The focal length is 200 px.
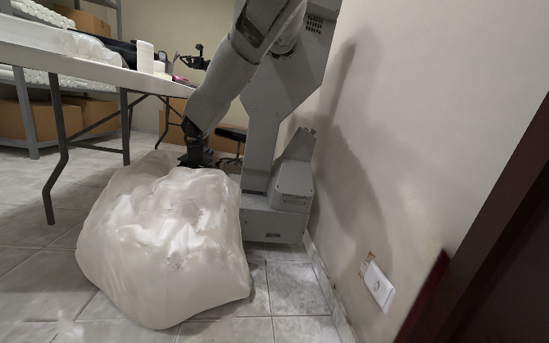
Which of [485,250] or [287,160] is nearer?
[485,250]

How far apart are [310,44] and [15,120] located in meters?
2.299

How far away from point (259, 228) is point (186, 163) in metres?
0.483

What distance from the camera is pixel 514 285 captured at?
0.309m

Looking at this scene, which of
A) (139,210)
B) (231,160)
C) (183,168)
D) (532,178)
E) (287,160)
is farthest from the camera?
(231,160)

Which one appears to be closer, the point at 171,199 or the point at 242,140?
the point at 171,199

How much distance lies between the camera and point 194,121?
0.643m

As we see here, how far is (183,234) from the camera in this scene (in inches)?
23.96

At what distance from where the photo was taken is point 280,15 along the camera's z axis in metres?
0.402

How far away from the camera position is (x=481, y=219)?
340mm

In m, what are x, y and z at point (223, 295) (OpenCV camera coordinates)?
(-0.189, 0.457, 0.714)

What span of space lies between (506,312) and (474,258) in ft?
0.300

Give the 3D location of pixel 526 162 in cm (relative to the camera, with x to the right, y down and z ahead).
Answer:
(38.9, -1.3, 29.8)

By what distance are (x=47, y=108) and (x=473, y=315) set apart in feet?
9.018

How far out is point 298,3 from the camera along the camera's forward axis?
1.326 ft

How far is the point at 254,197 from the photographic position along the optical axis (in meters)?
1.112

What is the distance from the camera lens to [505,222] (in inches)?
12.12

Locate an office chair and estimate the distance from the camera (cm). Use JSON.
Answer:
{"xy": [231, 133], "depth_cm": 195.5}
